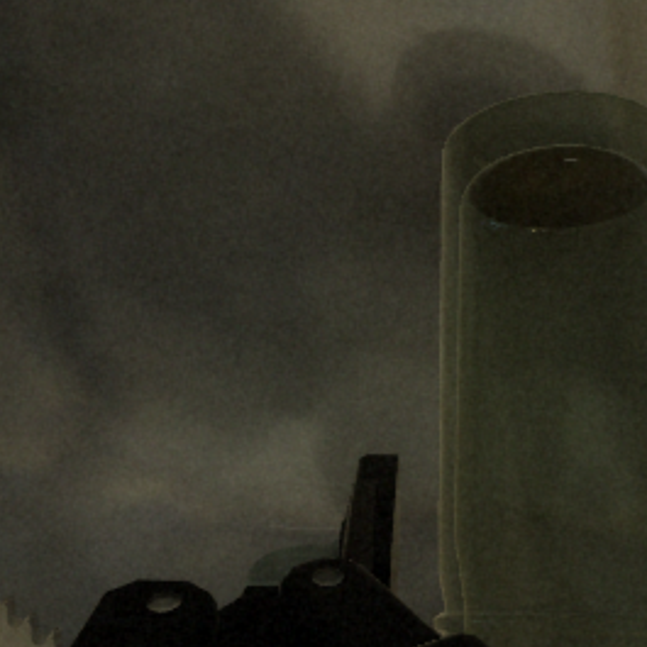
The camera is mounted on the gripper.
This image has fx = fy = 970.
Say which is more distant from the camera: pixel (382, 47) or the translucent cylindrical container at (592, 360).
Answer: pixel (382, 47)
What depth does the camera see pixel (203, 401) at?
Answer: 0.207 m
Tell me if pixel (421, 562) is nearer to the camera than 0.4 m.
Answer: yes
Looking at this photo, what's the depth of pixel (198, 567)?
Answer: 0.194 m
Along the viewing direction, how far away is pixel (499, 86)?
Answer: 0.203 m
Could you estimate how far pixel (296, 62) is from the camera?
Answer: 0.205 m
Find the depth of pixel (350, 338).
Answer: 0.206 m
